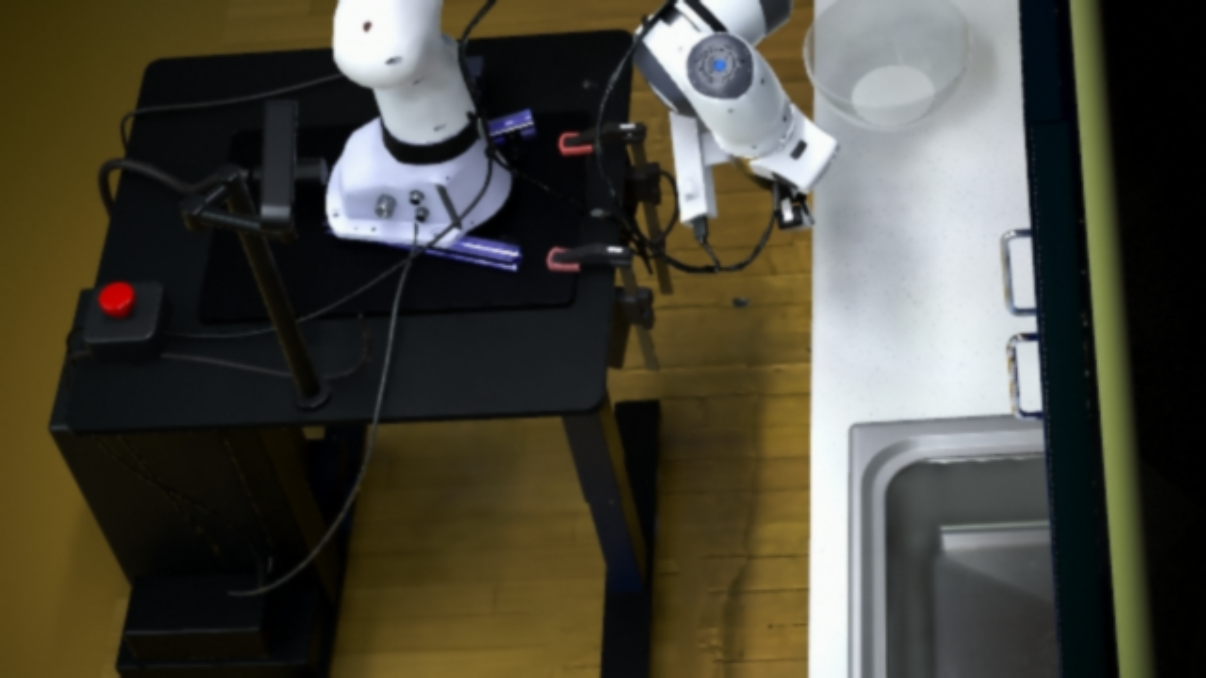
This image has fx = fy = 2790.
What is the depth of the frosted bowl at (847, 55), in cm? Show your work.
Physical span ≈ 20.0 cm
Edges: (805, 65), (970, 65)
Apparent span = 970 − 805 = 165 px
Distance from the camera = focal length × physical span ÷ apparent span = 2790 × 20.0 ÷ 165 = 338.2 cm
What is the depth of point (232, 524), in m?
3.79
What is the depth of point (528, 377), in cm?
320.1
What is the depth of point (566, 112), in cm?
343.6
